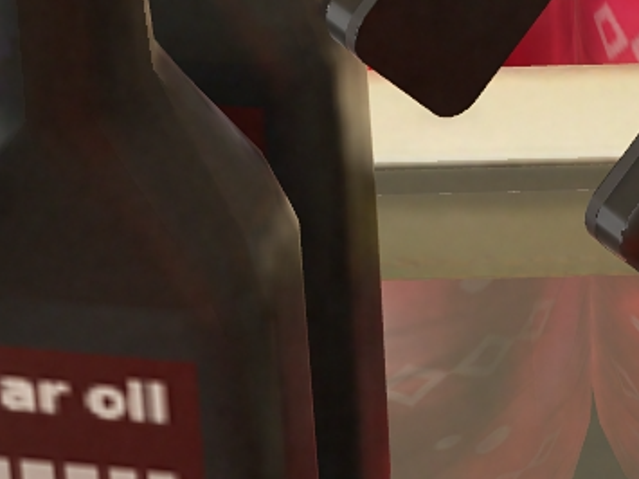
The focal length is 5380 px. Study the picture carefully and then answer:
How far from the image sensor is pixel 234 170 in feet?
2.276

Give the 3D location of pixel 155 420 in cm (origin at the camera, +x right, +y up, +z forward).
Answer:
(-2.1, -2.3, 69.6)

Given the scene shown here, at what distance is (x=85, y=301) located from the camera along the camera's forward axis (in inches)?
27.06

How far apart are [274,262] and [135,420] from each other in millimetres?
27

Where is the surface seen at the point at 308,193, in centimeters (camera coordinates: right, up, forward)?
(-0.1, 0.6, 74.4)

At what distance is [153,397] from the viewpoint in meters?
0.694

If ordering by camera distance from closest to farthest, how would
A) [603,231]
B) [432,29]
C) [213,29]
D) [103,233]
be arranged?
[603,231] < [432,29] < [103,233] < [213,29]

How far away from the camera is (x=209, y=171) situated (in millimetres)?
688

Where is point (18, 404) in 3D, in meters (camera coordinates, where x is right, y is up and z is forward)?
(-0.039, -0.021, 0.699)

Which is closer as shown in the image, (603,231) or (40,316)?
(603,231)

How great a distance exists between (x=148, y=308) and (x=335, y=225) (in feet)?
0.229

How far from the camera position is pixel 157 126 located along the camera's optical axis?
0.683 m

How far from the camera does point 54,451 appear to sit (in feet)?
2.305

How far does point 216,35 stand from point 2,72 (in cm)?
6.1

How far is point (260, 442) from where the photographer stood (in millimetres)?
700

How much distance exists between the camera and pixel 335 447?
2.531ft

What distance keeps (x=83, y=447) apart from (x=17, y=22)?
6.3 cm

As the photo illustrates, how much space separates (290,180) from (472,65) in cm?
14.1

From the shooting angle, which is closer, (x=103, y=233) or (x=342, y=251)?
(x=103, y=233)

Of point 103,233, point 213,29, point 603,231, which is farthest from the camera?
point 213,29

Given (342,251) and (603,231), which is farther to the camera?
(342,251)

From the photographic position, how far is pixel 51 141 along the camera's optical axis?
67.8 cm
